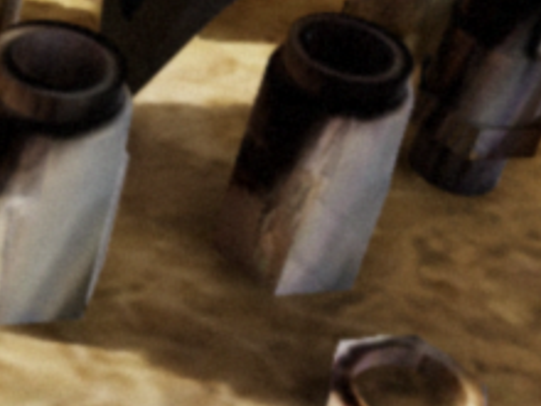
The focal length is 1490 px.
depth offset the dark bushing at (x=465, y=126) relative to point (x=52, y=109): 6.6 cm.
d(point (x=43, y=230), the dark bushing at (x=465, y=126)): 9.2 cm.
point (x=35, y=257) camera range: 23.0 cm.
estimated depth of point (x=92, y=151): 22.1 cm.
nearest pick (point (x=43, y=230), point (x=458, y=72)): Point (x=43, y=230).
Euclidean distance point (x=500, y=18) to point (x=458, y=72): 1.4 cm.
